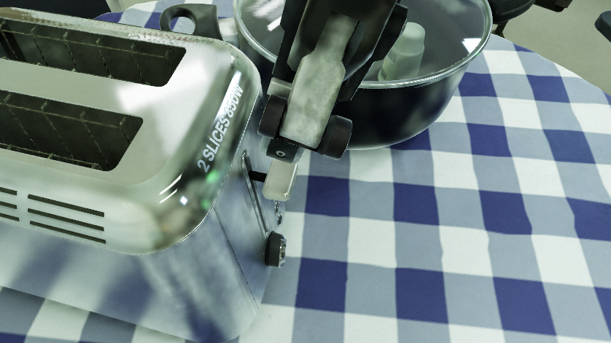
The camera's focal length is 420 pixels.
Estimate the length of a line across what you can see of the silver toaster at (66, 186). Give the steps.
Real span ≈ 19.8 cm
Edge pixels: (36, 295), (114, 22)
Apparent span = sqrt((114 - 36)^2 + (295 - 22)^2) = 284 px
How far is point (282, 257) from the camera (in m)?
0.307
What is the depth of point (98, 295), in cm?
26.7
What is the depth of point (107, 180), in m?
0.188
